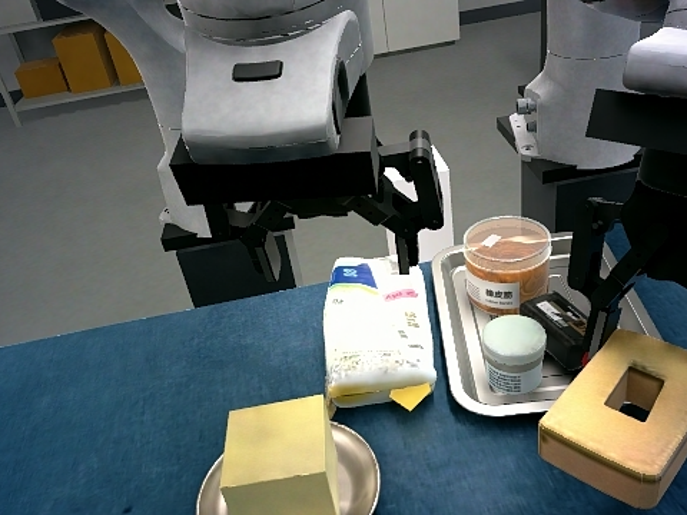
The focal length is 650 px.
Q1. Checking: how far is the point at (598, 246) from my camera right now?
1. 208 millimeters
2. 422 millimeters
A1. 2.

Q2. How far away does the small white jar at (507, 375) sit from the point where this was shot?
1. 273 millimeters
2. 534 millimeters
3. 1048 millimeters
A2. 2.

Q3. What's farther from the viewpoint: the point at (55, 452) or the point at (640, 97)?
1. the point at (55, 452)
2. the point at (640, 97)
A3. 1.

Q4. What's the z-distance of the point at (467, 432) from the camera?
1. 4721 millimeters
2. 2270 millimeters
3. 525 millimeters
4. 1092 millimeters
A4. 3.

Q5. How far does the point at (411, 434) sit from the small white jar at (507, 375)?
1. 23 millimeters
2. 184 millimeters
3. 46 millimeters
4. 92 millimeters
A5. 4.

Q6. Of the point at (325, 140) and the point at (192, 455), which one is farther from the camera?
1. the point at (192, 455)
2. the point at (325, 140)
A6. 1.

